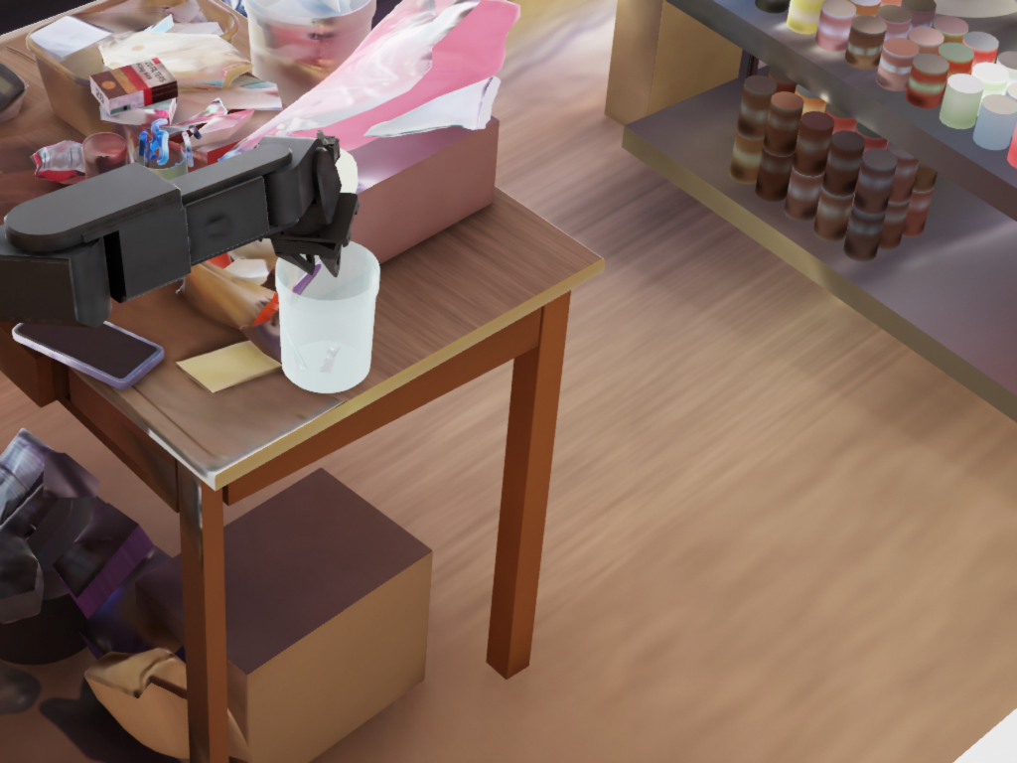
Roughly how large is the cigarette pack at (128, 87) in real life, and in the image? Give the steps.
True size: about 9.6 cm
Edges: (95, 97), (172, 76)
Size in pixels = sqrt((172 - 95)^2 + (97 - 76)^2) = 80 px
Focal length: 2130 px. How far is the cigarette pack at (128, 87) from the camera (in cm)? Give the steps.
Depth = focal length * true size / size in pixels = 2130 * 9.6 / 80 = 255.6 cm
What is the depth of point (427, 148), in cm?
258.5
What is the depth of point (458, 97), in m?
2.42
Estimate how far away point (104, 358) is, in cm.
242.2
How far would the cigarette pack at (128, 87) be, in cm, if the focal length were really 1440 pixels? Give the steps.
Depth = focal length * true size / size in pixels = 1440 * 9.6 / 80 = 172.8 cm
